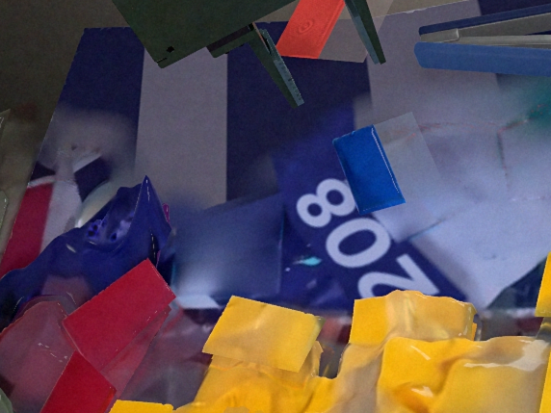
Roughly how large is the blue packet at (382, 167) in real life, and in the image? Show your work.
Actual size ≈ 4.9 cm
Endpoints: (347, 181), (429, 150)
Apparent size = √((429 - 347)² + (181 - 150)²) = 88 px
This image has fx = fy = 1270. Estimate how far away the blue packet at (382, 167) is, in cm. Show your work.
Depth = focal length · actual size / apparent size = 1270 · 4.9 / 88 = 70.7 cm
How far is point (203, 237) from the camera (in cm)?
73.7
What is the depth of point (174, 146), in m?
0.791
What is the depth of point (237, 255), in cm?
71.9
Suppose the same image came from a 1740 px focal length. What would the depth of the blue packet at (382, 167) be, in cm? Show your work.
Depth = focal length · actual size / apparent size = 1740 · 4.9 / 88 = 96.9 cm
